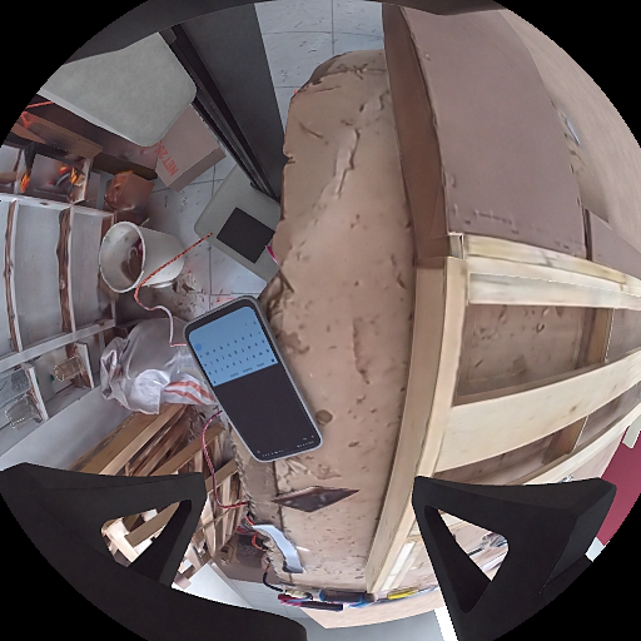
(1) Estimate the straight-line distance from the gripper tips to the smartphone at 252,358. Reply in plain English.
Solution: Distance is 5.8 inches.
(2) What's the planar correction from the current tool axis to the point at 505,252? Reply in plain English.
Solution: 6.0 inches right and 5.1 inches up in the tool frame.
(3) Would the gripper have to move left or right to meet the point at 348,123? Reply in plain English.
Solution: Hmm, right.
